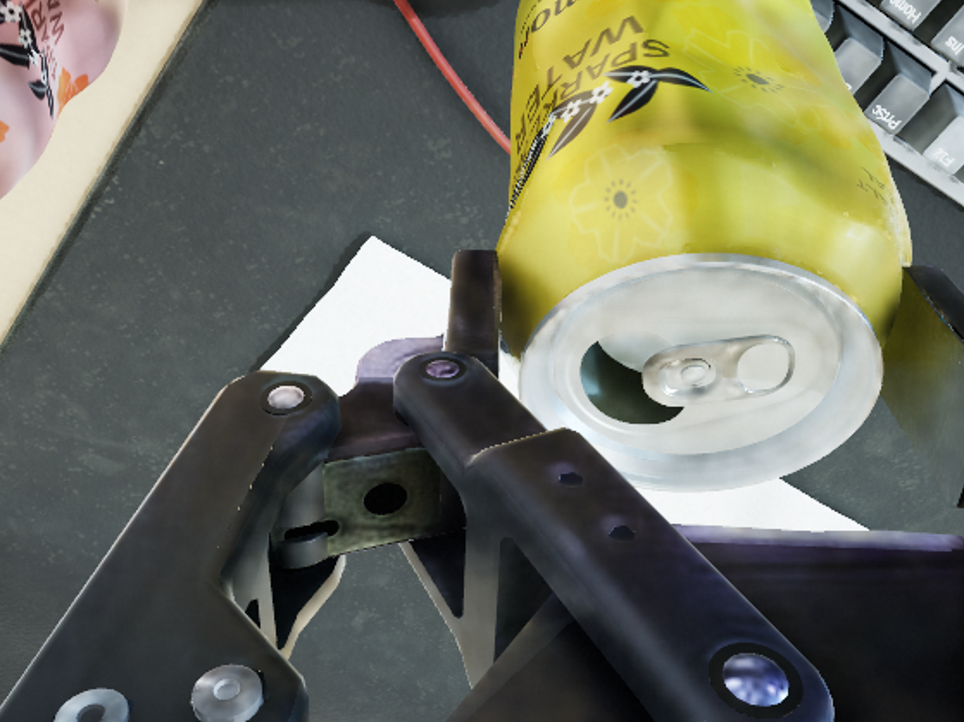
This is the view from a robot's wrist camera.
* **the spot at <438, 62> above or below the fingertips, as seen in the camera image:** Above
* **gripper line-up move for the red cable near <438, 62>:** Left 50 millimeters, up 2 millimeters
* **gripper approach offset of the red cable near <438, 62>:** 153 millimeters
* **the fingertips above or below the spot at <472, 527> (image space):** Above
